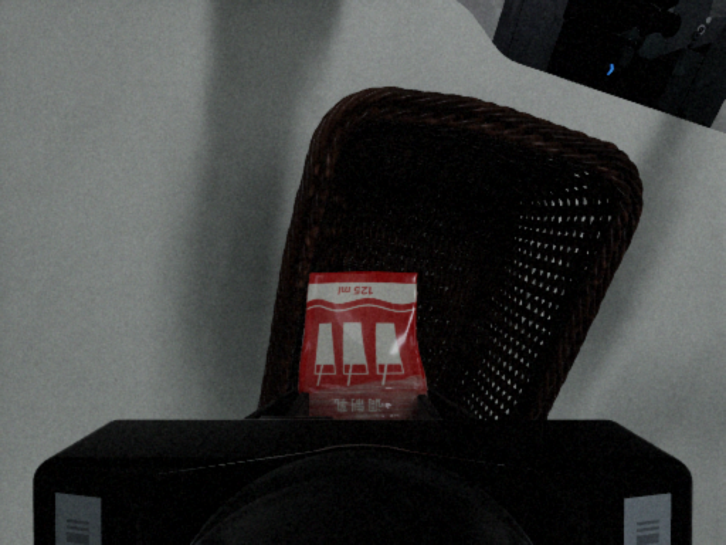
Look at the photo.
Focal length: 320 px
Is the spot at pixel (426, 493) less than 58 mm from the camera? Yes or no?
Yes.
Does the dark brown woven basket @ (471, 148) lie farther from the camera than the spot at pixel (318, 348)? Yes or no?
Yes.
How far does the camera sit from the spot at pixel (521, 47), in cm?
35.3 cm.
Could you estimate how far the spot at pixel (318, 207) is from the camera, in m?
0.161 m.
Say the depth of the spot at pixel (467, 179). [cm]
23.4 cm.
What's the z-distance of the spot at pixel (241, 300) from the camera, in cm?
28.2 cm.
